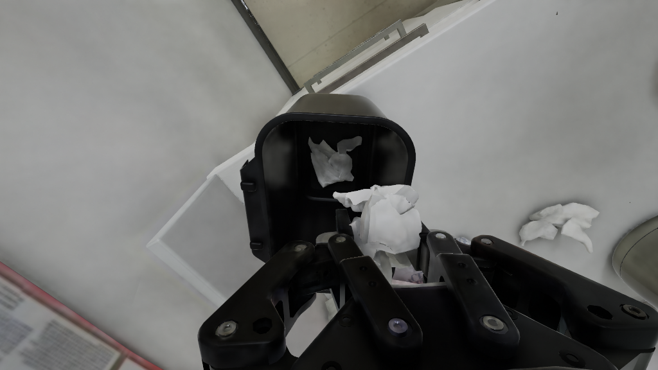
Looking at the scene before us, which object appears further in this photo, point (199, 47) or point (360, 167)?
point (199, 47)

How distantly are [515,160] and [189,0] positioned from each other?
773 mm

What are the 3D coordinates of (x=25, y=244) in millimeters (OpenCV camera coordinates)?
(-228, 45, 205)

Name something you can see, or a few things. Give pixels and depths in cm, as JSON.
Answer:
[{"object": "crumpled white tissue", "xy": [545, 220], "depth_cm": 41.6}]

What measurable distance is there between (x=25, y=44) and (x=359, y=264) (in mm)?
400

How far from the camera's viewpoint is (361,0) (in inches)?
40.18

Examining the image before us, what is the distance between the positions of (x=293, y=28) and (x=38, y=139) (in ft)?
3.33

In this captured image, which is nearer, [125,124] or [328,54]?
[125,124]

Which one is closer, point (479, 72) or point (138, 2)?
point (479, 72)

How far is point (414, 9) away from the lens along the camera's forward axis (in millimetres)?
1029

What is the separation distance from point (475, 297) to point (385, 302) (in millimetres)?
28

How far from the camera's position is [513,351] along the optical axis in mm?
68

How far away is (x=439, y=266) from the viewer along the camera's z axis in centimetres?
10.5

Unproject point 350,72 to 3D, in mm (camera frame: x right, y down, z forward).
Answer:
(35, -183, 442)

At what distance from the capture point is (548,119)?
358 millimetres

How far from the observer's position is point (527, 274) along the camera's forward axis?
10.4cm

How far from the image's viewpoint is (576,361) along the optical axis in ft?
0.22

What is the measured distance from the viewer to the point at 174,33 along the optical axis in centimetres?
52.9
